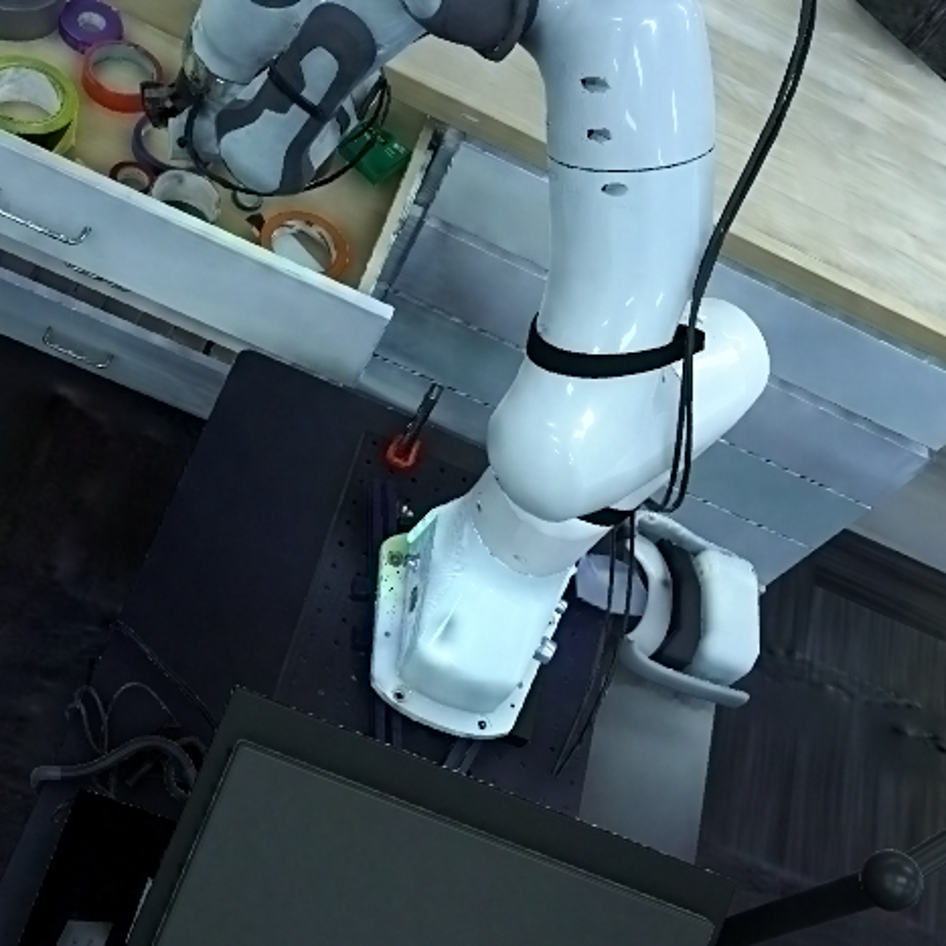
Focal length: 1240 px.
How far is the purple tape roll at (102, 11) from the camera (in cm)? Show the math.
Actual size ≈ 7.5 cm
Edges: (59, 27), (123, 27)
Apparent size = 123 − 59 = 64 px
Distance from the camera = focal length × actual size ÷ apparent size = 1240 × 7.5 ÷ 64 = 145.3 cm
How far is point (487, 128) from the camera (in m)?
1.451
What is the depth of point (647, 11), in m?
0.739
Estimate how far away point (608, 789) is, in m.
1.201
